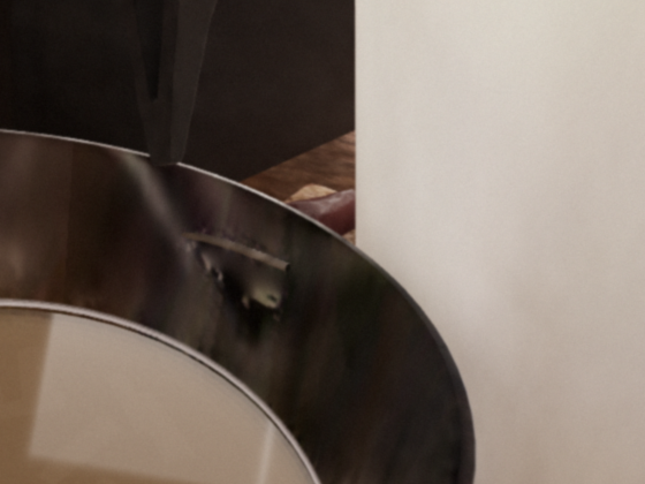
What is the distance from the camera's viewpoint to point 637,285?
0.573 ft

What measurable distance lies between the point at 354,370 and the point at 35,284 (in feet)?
0.480

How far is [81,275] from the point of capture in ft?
1.012

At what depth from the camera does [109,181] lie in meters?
0.297

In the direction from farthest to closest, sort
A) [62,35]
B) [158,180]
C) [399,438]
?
[62,35], [158,180], [399,438]

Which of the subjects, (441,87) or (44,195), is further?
(44,195)

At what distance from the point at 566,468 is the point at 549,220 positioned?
0.074 meters

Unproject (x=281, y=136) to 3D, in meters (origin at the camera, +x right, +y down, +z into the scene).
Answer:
(-0.033, -0.084, 0.606)

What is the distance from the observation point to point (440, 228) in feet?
0.687

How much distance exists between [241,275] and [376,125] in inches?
3.38

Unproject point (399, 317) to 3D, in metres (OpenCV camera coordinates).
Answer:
(0.022, 0.022, 0.222)

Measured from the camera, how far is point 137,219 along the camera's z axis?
29.9cm

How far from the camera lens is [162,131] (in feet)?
0.573

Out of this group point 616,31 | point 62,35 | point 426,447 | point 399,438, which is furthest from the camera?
point 62,35

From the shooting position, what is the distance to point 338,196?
1.779 feet

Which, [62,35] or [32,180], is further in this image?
[62,35]

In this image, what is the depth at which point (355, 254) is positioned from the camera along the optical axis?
0.245 metres

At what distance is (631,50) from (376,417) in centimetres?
12.5

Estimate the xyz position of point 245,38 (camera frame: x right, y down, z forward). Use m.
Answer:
(-0.052, -0.138, 0.513)

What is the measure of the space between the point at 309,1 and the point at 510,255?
41.5 centimetres

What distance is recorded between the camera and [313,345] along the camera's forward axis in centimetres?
26.1

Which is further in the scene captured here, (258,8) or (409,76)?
(258,8)
